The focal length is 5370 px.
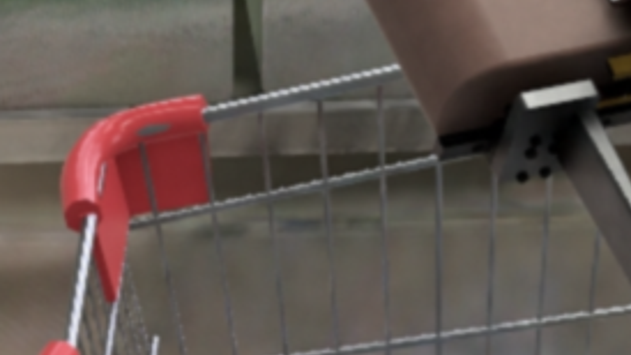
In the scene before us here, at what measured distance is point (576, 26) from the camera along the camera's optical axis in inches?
65.68

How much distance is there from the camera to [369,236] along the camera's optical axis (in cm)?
277.0

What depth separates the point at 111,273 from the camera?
2.587 m

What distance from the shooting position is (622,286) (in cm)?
279.5

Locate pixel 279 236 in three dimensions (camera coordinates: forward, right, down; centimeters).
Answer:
(276.6, -1.8, 3.0)

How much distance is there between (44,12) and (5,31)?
0.072ft

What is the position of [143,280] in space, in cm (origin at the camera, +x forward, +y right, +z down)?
(276.9, -8.8, 5.3)

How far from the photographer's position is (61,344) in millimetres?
2423

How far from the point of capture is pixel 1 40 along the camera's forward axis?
8.893ft

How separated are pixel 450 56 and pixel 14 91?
108.1cm

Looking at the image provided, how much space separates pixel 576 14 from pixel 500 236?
43.63 inches

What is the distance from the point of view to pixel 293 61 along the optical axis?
2.729 m

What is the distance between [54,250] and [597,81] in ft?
3.620

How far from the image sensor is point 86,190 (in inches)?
101.37

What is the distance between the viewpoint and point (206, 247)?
2765 millimetres

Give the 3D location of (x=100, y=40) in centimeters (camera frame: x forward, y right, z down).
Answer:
(271.5, -10.9, -6.9)
